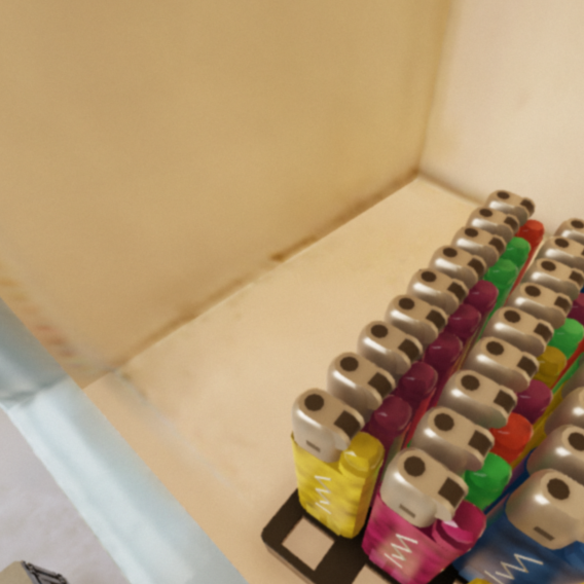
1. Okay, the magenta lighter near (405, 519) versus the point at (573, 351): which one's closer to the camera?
the magenta lighter near (405, 519)
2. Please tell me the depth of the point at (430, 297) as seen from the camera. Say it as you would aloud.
twelve centimetres
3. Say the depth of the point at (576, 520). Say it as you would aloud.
seven centimetres
